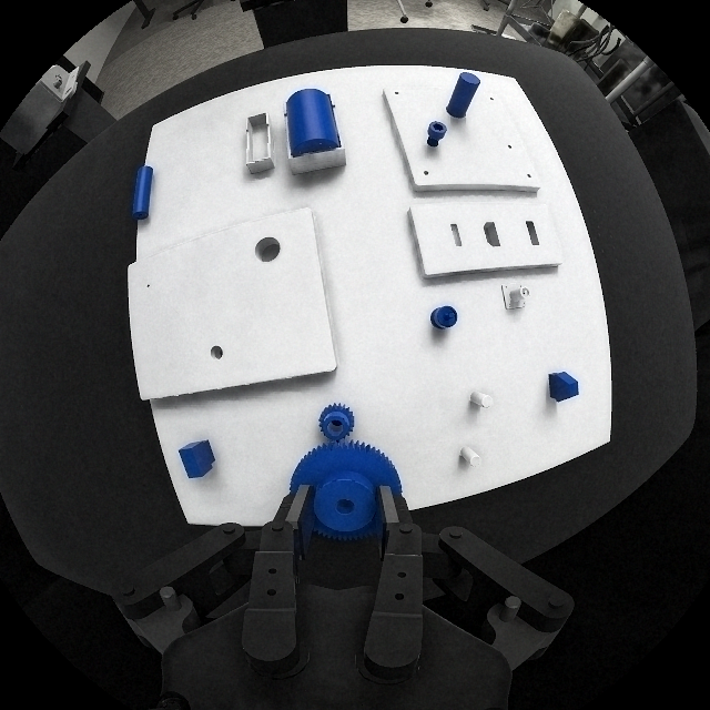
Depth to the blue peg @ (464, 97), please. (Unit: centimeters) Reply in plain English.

The estimated depth of the blue peg @ (464, 97) from the camera is 14.3 cm.

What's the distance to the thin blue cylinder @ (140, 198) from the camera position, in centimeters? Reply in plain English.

The thin blue cylinder @ (140, 198) has a depth from the camera of 16.6 cm.

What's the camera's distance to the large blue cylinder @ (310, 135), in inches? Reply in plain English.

The z-distance from the camera to the large blue cylinder @ (310, 135) is 5.7 in.

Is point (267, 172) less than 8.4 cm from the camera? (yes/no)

No.

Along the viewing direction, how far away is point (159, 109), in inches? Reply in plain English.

Point (159, 109) lies at roughly 7.1 in from the camera.

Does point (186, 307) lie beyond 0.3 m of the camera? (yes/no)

No.

